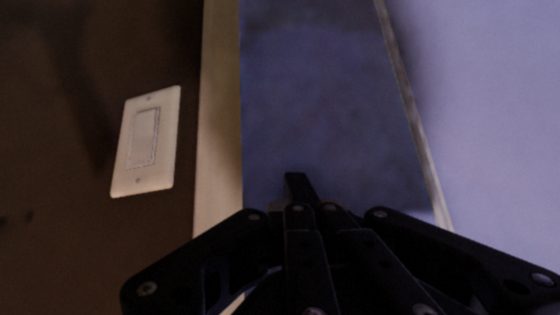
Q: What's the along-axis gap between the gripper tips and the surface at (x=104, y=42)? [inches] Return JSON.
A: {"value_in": 12.6}
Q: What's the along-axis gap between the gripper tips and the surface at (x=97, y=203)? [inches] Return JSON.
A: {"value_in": 5.6}
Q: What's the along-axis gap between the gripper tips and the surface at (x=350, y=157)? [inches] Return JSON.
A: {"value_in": 0.4}
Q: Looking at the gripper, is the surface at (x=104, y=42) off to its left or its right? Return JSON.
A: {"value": "left"}
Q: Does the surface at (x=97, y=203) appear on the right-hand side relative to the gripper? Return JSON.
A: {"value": false}
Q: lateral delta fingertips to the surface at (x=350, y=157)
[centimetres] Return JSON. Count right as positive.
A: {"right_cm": 3.3}
